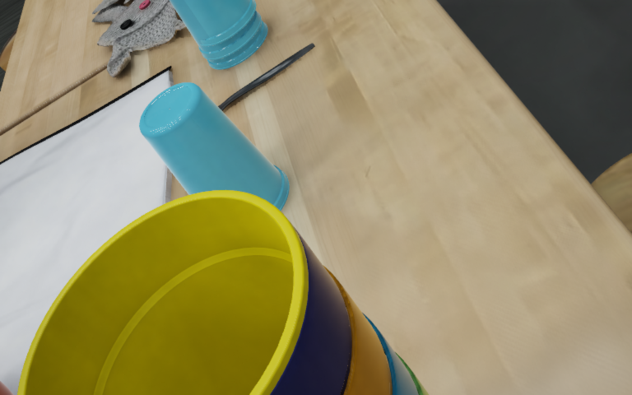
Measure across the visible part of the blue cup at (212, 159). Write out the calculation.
Physical size ≈ 6.1 cm
Edge pixels: (183, 188), (241, 131)
Size in the image = √((241 - 183)² + (188 - 131)²) = 81 px
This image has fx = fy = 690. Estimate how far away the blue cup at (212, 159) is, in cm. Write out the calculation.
Distance from the camera = focal length · physical size / size in the image = 690 · 6.1 / 81 = 52.0 cm
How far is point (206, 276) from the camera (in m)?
0.22
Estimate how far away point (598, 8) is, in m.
2.00
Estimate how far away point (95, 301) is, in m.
0.21
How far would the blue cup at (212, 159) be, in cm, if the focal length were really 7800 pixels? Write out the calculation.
Distance from the camera = focal length · physical size / size in the image = 7800 · 6.1 / 81 = 587.4 cm
